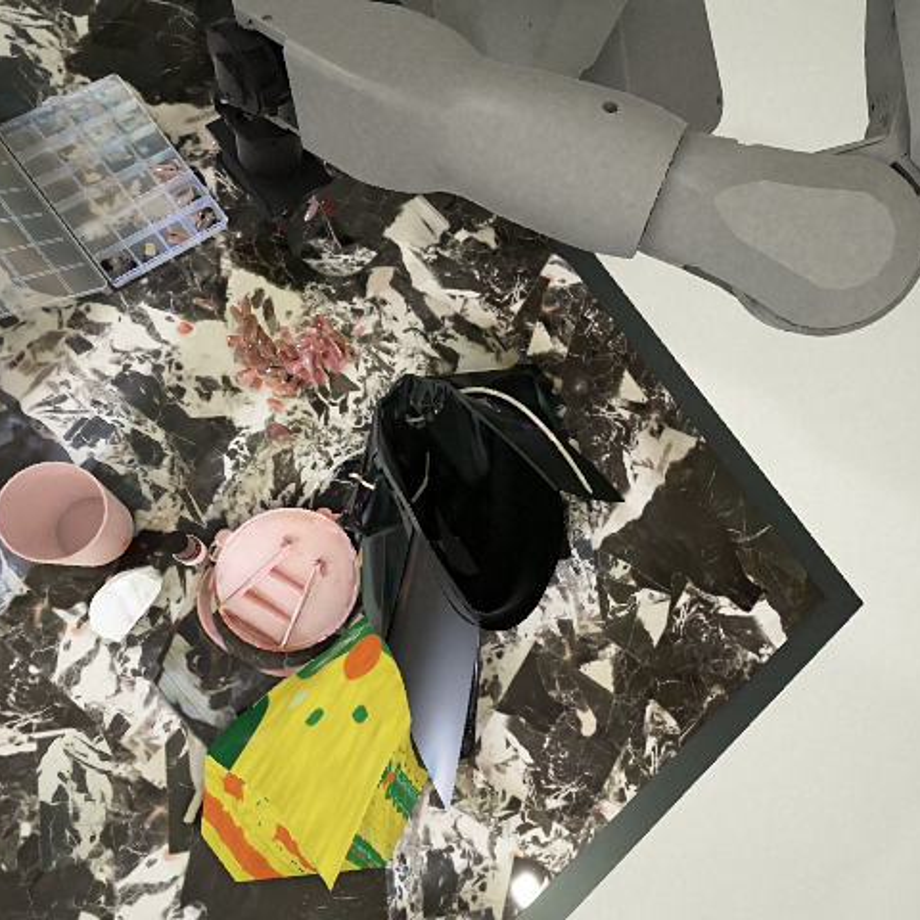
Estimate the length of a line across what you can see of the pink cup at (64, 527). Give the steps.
Physical size ≈ 8.3 cm
Opposite edges: (64, 462), (64, 565)
Size in pixels = 565 - 462 = 103 px
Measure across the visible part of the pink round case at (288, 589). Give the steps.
Physical size ≈ 13.8 cm
Opposite edges: (275, 509), (298, 649)
Size in pixels = sqrt((298 - 275)^2 + (649 - 509)^2) = 142 px
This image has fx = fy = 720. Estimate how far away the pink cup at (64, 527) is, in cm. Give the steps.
Distance = focal length * physical size / size in pixels = 720 * 8.3 / 103 = 58.0 cm
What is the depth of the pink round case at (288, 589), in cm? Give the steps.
Distance = focal length * physical size / size in pixels = 720 * 13.8 / 142 = 70.0 cm
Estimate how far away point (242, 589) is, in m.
0.69
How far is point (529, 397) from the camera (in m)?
0.80
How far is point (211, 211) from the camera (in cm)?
76.3
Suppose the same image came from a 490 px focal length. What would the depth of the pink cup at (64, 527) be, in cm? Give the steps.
Distance = focal length * physical size / size in pixels = 490 * 8.3 / 103 = 39.5 cm
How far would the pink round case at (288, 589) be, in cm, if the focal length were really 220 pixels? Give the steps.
Distance = focal length * physical size / size in pixels = 220 * 13.8 / 142 = 21.4 cm
